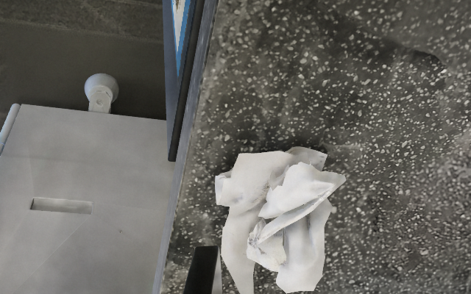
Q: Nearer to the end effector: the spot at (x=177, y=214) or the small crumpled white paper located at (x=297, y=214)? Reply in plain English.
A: That would be the small crumpled white paper located at (x=297, y=214).
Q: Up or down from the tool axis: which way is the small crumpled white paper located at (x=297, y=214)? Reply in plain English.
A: In gripper coordinates, pointing straight at the small crumpled white paper located at (x=297, y=214) requires the gripper to move down.
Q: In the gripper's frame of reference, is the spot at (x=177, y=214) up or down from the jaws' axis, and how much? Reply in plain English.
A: The up/down move of the end effector in its own frame that lines it up with the spot at (x=177, y=214) is 4.0 cm down.
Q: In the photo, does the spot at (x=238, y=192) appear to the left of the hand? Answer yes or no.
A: yes
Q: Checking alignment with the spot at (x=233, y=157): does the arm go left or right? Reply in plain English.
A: Easy: left.
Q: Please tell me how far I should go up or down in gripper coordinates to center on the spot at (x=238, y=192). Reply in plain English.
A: In the gripper's frame, the vertical correction needed to align with the spot at (x=238, y=192) is 1.3 cm down.
